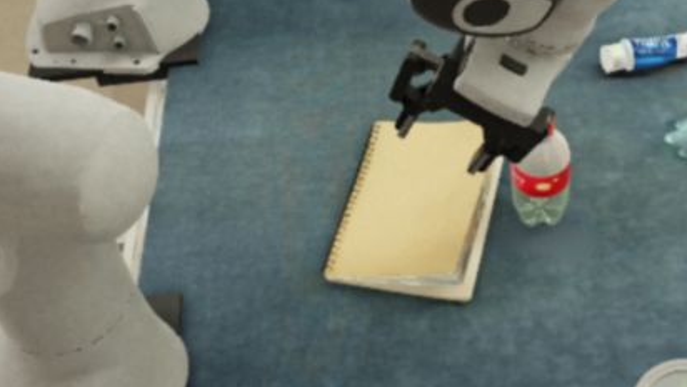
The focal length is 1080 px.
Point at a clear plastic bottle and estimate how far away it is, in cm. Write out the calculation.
Position in the image: (537, 196)
Opposite edges: (512, 175), (569, 175)
Span in the image = 569 - 512 = 57 px
Real span ~ 5.5 cm
Distance = focal length * real span / span in the image = 1080 * 5.5 / 57 = 104.2 cm
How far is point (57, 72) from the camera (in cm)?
129.1
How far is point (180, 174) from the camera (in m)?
1.182
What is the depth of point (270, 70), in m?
1.282
